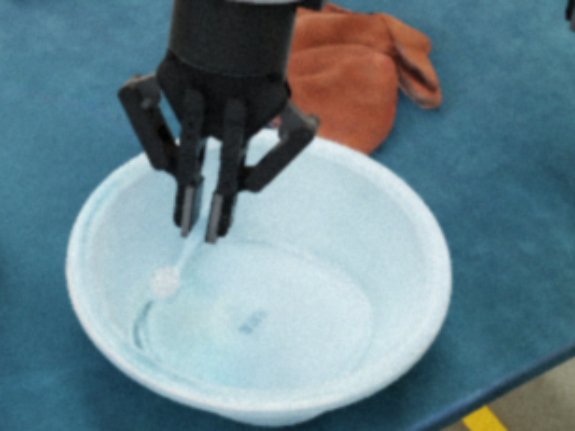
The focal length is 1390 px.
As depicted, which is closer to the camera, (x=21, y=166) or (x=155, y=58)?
(x=21, y=166)

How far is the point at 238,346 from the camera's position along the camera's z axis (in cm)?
100.1

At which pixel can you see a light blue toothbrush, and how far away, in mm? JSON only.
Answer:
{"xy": [165, 278], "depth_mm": 828}

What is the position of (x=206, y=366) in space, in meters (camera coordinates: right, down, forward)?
(-0.058, 0.107, 0.987)

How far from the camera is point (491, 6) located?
1.32m

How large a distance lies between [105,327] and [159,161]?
116 mm

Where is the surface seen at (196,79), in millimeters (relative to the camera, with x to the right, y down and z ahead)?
(-56, -84, 856)

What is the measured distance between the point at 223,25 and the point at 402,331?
26.4 centimetres

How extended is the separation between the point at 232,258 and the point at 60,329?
0.465 ft

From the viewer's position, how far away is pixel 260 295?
1036mm

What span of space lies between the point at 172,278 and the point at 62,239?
0.26 meters

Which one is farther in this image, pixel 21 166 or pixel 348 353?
pixel 21 166

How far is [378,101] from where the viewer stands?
118.1 cm

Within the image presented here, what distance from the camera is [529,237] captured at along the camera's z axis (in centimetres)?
110.7

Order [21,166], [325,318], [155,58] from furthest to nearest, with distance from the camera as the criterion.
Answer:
[155,58] > [21,166] > [325,318]

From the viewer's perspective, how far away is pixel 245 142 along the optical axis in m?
0.89

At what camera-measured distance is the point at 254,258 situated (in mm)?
1063

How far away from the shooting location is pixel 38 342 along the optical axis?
1.00 meters
